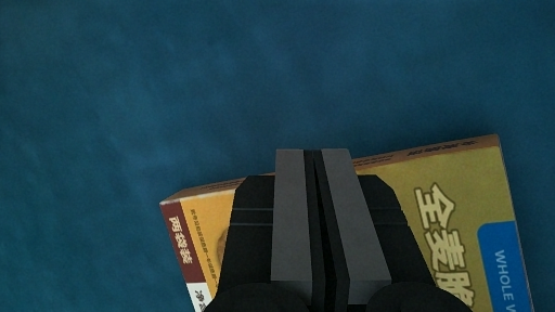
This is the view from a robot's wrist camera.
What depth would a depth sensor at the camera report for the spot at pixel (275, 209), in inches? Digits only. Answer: 2.7
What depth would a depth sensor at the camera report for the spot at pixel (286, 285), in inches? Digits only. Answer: 2.2
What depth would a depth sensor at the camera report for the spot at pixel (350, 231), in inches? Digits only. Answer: 2.5
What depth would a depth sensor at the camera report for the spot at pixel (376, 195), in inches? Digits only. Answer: 3.1
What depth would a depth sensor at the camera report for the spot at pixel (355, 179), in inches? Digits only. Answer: 2.9
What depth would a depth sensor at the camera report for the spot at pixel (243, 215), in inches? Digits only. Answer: 2.9
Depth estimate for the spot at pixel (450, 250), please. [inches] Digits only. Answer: 6.6
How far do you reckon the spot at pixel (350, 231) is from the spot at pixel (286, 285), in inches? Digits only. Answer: 0.5
